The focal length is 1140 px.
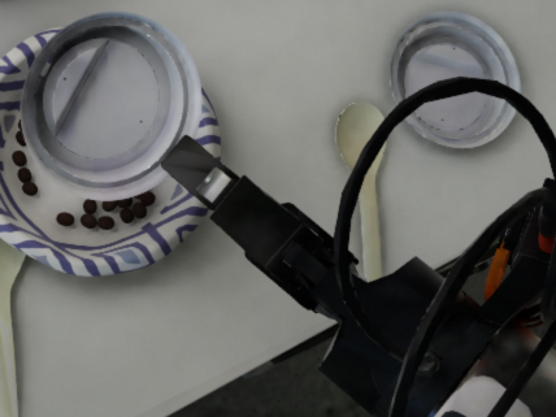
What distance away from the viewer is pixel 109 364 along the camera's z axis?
68.1 cm

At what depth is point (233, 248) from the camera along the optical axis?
714 mm

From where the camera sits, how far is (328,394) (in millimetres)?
1621

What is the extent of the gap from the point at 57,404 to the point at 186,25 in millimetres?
252

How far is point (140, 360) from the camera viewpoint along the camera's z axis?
0.686 m

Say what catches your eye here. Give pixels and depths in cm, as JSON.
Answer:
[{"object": "coffee lid", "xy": [122, 138], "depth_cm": 58.2}]

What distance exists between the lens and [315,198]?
0.734 metres

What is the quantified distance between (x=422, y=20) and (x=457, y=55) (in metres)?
0.035

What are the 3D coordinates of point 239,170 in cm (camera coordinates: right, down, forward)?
(-2.4, -2.4, 72.5)

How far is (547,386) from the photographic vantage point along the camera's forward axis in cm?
50.7

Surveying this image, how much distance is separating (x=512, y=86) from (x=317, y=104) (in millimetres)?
136

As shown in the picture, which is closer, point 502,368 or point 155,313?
point 502,368

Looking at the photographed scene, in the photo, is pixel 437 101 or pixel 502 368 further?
pixel 437 101

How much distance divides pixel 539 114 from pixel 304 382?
123.1 centimetres

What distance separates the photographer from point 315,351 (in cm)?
162.9

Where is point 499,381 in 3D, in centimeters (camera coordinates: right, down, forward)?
(9.8, 7.7, 50.5)

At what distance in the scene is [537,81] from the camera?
2.597 feet

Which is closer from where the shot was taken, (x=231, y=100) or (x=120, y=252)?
(x=120, y=252)
